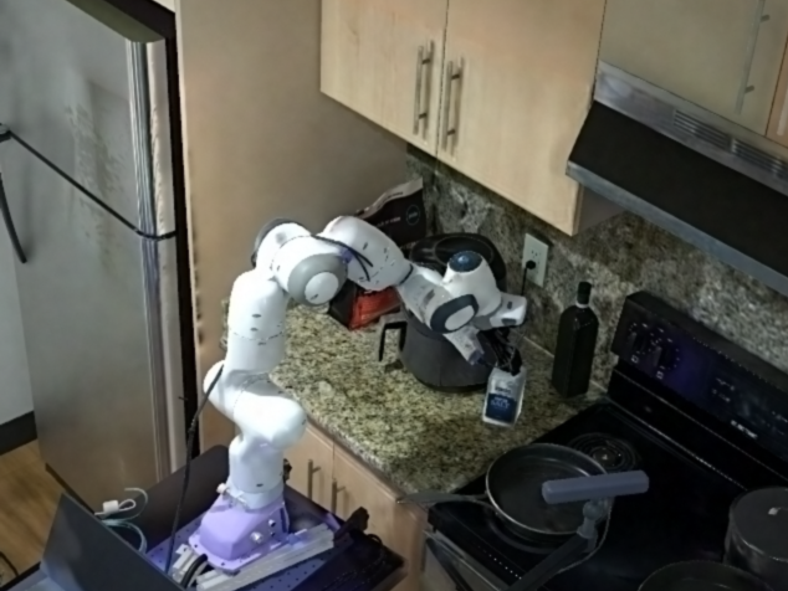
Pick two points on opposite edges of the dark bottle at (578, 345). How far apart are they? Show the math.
Actual size: about 9.2 cm
Edges: (557, 342), (595, 348)
Size in pixels = sqrt((595 - 557)^2 + (348 - 342)^2) = 38 px
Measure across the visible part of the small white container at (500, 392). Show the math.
Actual size: about 8.4 cm
Edges: (486, 392), (521, 398)
Size in pixels = sqrt((521 - 486)^2 + (398 - 392)^2) = 36 px
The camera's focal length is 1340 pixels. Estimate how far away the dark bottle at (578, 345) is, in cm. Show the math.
Distance = focal length * actual size / size in pixels = 1340 * 9.2 / 38 = 324.4 cm
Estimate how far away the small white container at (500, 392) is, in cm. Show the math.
Distance = focal length * actual size / size in pixels = 1340 * 8.4 / 36 = 312.7 cm
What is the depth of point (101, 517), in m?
3.923
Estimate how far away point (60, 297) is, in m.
3.558
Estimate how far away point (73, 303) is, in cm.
350.6
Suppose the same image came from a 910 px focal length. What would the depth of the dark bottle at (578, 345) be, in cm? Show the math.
Distance = focal length * actual size / size in pixels = 910 * 9.2 / 38 = 220.3 cm
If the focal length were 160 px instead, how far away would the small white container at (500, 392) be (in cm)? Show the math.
Distance = focal length * actual size / size in pixels = 160 * 8.4 / 36 = 37.3 cm
